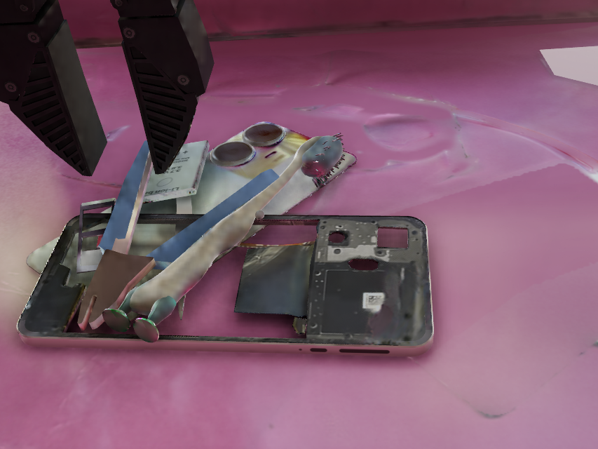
**Question:** For this image, determine the depth of the spot at (528, 311). (in mm) Return JSON.
**Answer:** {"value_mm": 293}

**Question:** dist the spot at (447, 163) to the spot at (445, 323) in mm? Return JSON.
**Answer:** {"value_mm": 125}

**Question:** Taking 500 mm as the threshold, is the spot at (368, 368) beyond it from the camera? Return JSON.
**Answer:** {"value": false}

**Question:** How far away from the viewer does the spot at (447, 163) sit in mm? Return JSON.
**Answer:** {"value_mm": 389}

